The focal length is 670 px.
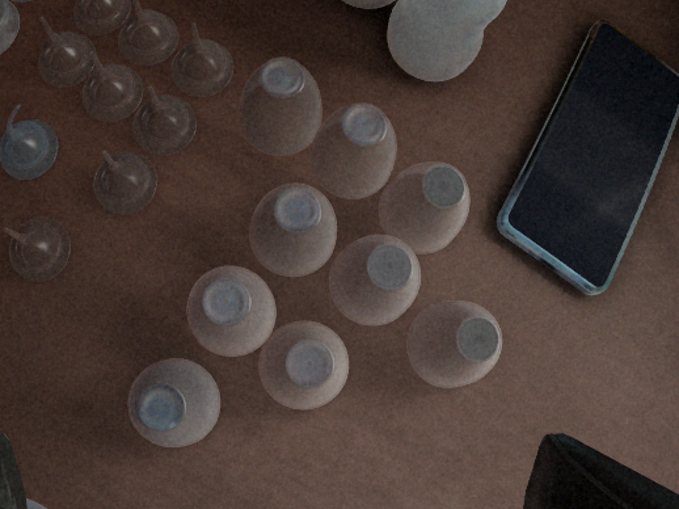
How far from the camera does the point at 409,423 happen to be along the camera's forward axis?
1.101 feet

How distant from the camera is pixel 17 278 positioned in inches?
12.85

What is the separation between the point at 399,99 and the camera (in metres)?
0.37

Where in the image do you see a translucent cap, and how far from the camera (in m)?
(437, 343), 0.306 m

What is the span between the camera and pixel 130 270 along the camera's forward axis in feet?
1.10

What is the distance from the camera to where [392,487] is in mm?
329

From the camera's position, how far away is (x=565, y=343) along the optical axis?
35.2 centimetres

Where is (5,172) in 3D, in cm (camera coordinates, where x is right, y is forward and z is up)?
(-18.2, 33.6, 4.6)

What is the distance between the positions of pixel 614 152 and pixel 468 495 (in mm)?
206

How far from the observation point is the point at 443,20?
0.30 m

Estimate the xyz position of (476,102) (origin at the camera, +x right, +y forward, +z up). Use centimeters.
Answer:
(7.8, 37.2, 8.6)

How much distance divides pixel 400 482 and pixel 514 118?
209 mm

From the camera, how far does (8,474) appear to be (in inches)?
2.93
